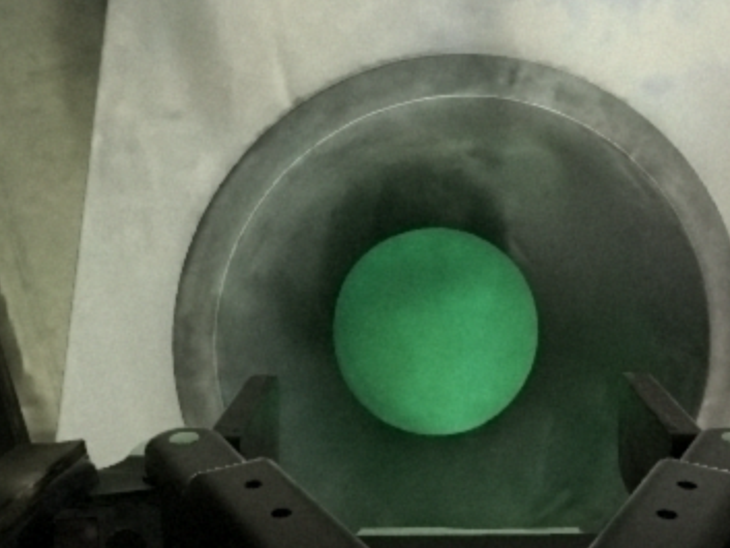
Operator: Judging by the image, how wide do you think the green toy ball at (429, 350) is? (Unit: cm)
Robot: Approximately 6.2 centimetres
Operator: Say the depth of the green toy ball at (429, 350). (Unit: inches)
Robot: Approximately 9.1 inches
